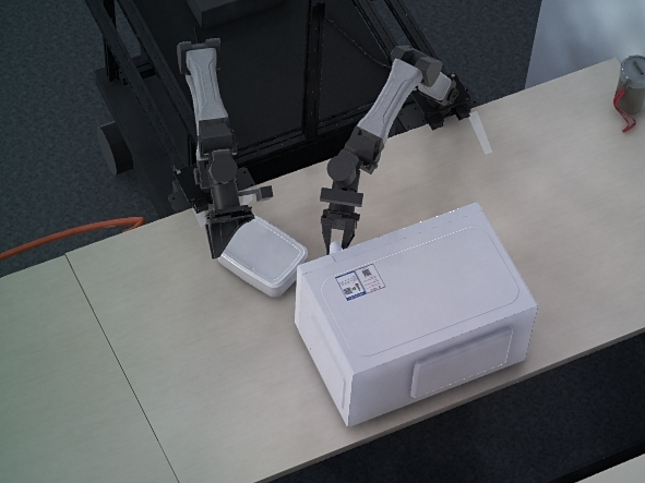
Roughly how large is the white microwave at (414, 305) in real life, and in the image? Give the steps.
True span ≈ 48.9 cm
Opposite edges: (306, 347), (516, 267)
Span in the image = √((516 − 306)² + (347 − 267)²) = 225 px
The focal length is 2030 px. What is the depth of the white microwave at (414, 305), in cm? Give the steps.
Distance from the camera = focal length × true span / span in the image = 2030 × 48.9 / 225 = 441.2 cm
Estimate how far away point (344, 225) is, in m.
4.40
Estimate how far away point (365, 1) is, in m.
5.03
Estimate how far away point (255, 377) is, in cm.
446.5
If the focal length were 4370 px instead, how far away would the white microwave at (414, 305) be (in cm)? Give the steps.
Distance from the camera = focal length × true span / span in the image = 4370 × 48.9 / 225 = 949.7 cm
